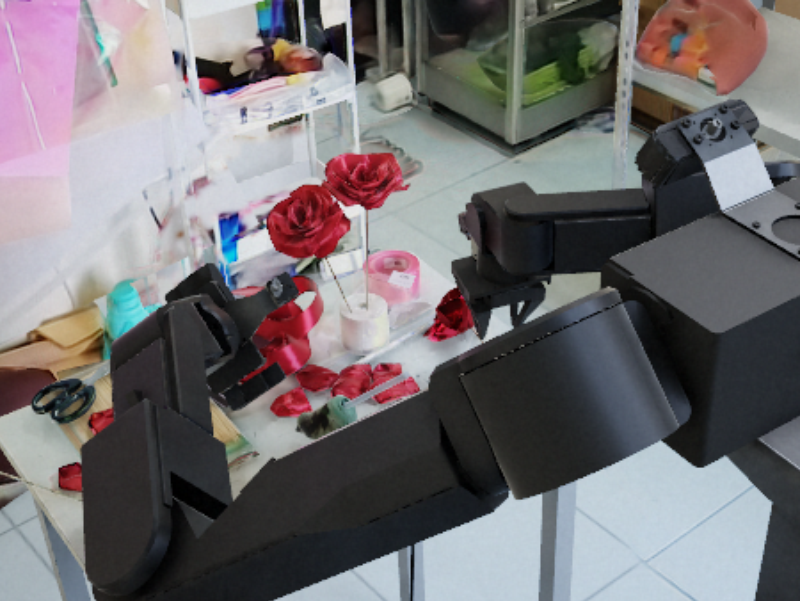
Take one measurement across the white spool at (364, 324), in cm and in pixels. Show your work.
Physical size ~ 6.0 cm
Endpoints: (339, 324), (388, 324)
Apparent size = 388 - 339 = 49 px
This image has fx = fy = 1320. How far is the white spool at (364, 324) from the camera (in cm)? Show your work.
Distance from the camera = focal length * physical size / apparent size = 1320 * 6.0 / 49 = 161.6 cm
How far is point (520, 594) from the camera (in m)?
2.253
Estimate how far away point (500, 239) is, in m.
1.413
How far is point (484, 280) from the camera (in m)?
1.507
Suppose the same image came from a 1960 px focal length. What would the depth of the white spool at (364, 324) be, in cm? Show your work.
Distance from the camera = focal length * physical size / apparent size = 1960 * 6.0 / 49 = 240.0 cm
